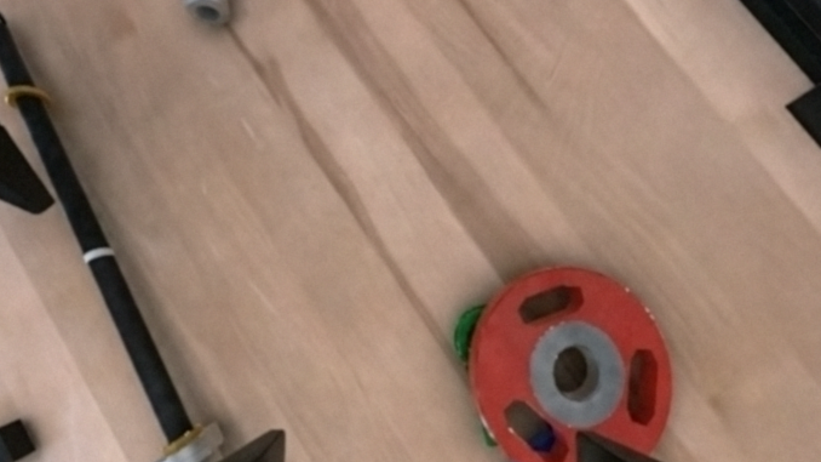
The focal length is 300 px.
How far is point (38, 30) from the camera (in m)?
0.20
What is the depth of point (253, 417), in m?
0.17
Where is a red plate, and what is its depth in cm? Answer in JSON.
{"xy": [526, 365], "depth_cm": 13.7}
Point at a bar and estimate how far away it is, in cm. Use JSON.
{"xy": [188, 460], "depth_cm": 14.5}
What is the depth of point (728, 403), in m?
0.15
